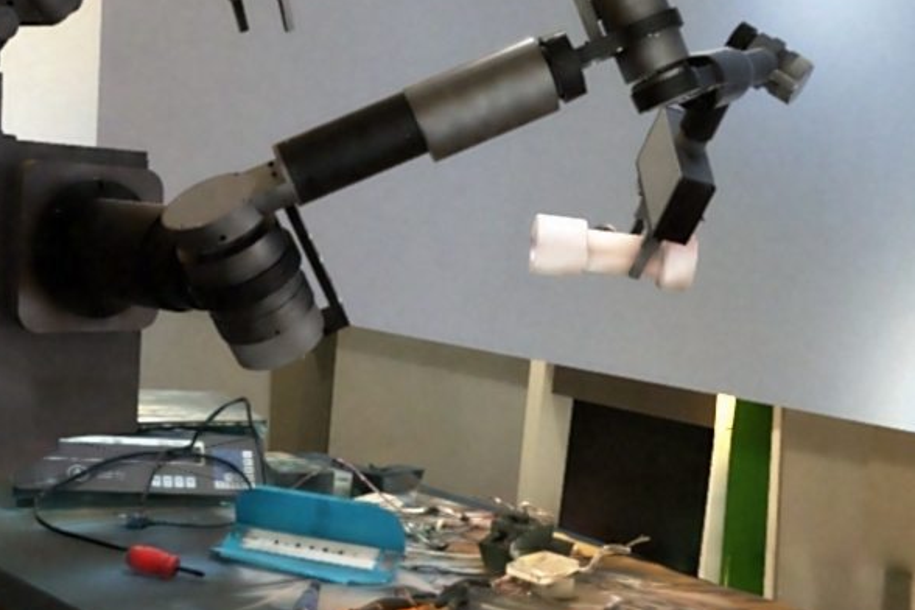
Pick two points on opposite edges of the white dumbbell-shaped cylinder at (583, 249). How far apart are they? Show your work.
Actual size ≈ 12.9 cm
Edge pixels: (530, 243), (636, 256)
Apparent size = √((636 − 530)² + (256 − 243)²) = 107 px
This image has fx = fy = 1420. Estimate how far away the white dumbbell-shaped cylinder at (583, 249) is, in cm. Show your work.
Distance from the camera = focal length × actual size ÷ apparent size = 1420 × 12.9 ÷ 107 = 171.2 cm
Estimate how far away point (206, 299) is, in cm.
117.3
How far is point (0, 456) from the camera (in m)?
1.403
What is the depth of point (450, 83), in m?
1.153
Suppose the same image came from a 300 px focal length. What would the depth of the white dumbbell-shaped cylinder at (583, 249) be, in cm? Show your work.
Distance from the camera = focal length × actual size ÷ apparent size = 300 × 12.9 ÷ 107 = 36.2 cm
